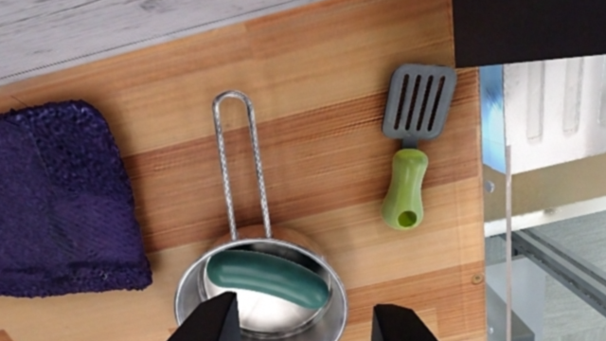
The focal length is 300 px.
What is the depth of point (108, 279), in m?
0.176
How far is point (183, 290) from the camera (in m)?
0.163
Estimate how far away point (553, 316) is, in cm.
89.9
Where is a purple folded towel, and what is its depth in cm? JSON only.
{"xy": [45, 188], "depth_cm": 15.7}
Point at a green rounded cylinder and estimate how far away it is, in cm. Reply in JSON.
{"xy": [265, 279], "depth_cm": 16.7}
